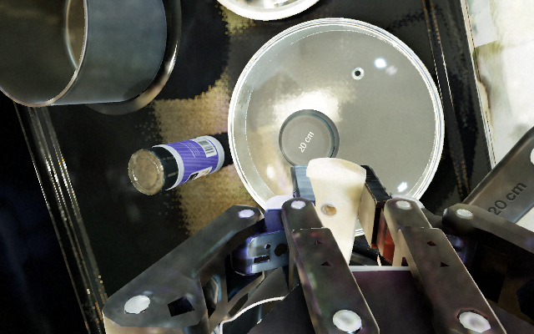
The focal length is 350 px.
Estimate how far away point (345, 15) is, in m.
0.335
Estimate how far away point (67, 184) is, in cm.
54.2
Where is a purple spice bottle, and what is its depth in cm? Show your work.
Pixel: (209, 153)
Edges: (187, 140), (198, 177)
Span in the image = √((198 - 187)² + (177 - 140)²) = 39 px
Real span ≈ 4.2 cm
Distance from the camera = focal length × real span / span in the image = 350 × 4.2 / 39 = 37.7 cm
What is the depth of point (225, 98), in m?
0.405
